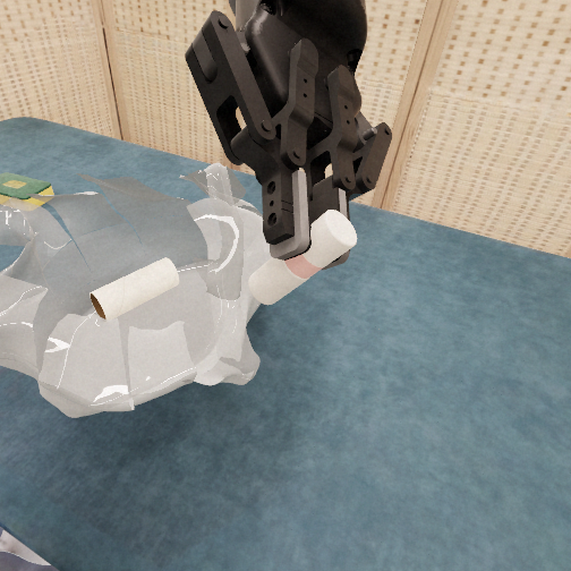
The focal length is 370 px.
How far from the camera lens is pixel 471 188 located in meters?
0.998

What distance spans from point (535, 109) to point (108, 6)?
1215mm

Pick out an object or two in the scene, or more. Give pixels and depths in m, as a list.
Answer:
- glue stick [271,277]: 0.184 m
- white cardboard tube [136,287]: 0.464 m
- clear plastic bag [65,350]: 0.303 m

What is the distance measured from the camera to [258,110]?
16.0 centimetres

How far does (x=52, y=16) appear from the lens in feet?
3.253

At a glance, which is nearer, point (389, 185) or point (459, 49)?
point (459, 49)

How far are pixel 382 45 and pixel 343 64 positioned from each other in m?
0.822

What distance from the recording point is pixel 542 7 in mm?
757

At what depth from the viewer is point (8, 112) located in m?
0.966

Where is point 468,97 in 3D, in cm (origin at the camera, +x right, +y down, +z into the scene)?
(41.7, -44.1, 88.6)

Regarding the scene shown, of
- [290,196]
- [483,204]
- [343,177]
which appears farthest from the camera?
[483,204]

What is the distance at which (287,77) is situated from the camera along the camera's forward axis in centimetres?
18.0

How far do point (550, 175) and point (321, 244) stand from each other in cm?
99.7

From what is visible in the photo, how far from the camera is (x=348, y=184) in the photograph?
19.2cm

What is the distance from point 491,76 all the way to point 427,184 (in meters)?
0.270

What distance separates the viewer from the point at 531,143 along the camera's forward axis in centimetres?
89.5

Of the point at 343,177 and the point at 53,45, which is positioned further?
the point at 53,45

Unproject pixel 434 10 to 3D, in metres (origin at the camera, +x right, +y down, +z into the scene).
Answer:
(0.314, -0.594, 0.811)
